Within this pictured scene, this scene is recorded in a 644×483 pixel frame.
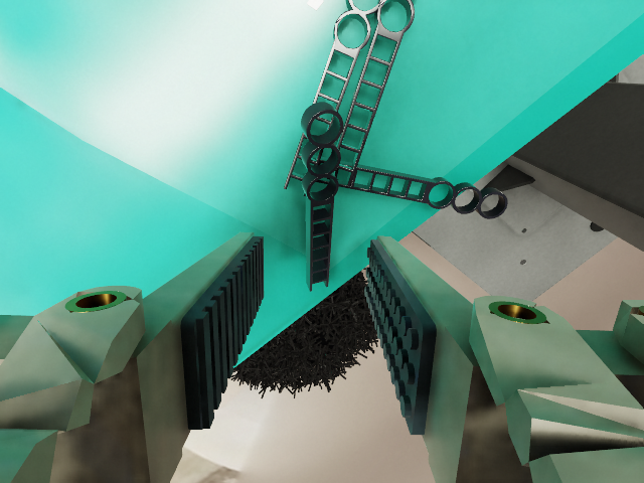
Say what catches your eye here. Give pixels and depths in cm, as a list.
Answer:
- black plastic strip [317,274]: 12.8 cm

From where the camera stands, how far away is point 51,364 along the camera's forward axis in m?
0.029

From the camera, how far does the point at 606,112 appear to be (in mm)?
377

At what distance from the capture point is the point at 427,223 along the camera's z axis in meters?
0.625

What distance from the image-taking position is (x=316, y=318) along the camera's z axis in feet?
2.281

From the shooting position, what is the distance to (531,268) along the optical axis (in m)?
0.666

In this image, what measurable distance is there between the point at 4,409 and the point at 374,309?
0.075 m

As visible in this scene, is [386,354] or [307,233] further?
[307,233]

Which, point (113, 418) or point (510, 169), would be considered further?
point (510, 169)

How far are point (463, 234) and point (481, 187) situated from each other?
0.310 ft

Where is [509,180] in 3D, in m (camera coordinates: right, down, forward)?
(0.292, -0.095, 0.537)

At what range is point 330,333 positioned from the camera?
71.3 cm

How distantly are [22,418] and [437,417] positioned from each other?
4.6cm

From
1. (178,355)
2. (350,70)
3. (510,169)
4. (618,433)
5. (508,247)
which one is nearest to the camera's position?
(618,433)

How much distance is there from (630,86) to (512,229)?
297 mm

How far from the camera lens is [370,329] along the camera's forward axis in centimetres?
71.8

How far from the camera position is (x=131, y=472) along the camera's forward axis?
0.040 metres

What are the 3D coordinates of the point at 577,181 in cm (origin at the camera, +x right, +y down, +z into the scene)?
(26.2, -6.1, 35.5)
